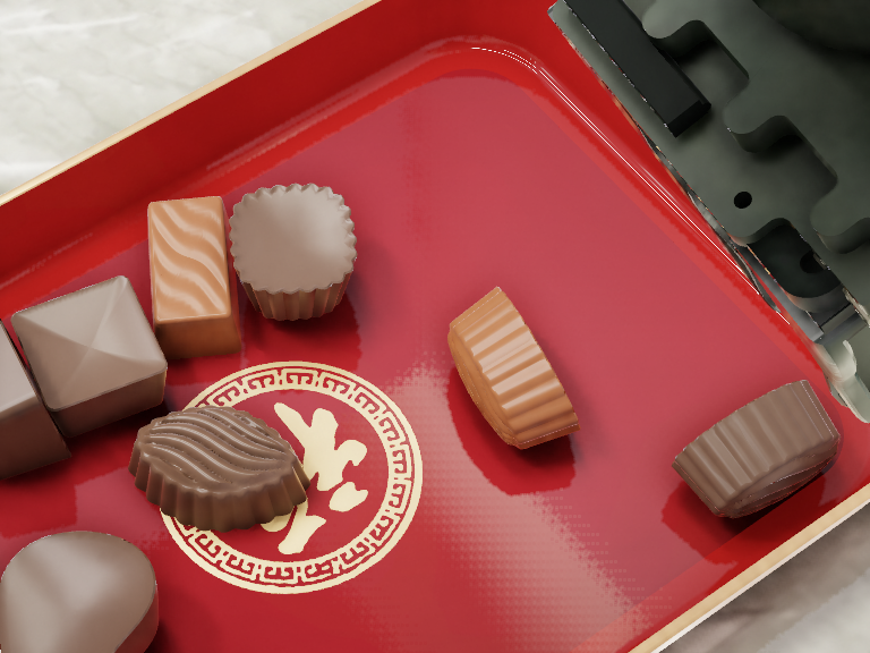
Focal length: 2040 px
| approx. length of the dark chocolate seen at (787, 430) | 3.2 cm |
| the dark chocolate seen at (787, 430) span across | 2.1 cm |
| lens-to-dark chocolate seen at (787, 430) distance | 41.4 cm |
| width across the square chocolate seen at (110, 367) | 2.6 cm |
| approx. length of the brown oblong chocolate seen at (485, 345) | 3.3 cm |
